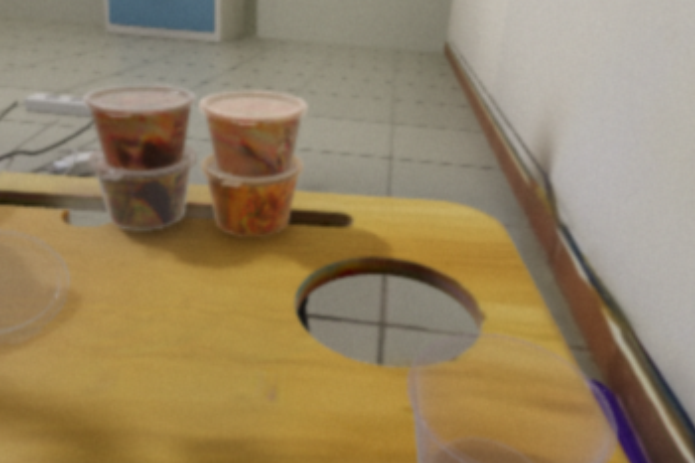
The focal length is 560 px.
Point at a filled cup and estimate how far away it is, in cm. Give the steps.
Pixel: (139, 118)
Edges: (95, 128), (186, 128)
Span in the image = 186 - 95 = 91 px
Physical span ~ 4.2 cm
Distance from the camera = focal length * physical span / span in the image = 560 * 4.2 / 91 = 25.8 cm
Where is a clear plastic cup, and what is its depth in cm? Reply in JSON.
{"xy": [513, 442], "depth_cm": 17.0}
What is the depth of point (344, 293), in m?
0.661
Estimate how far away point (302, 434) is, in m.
0.171
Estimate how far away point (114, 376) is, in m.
0.189
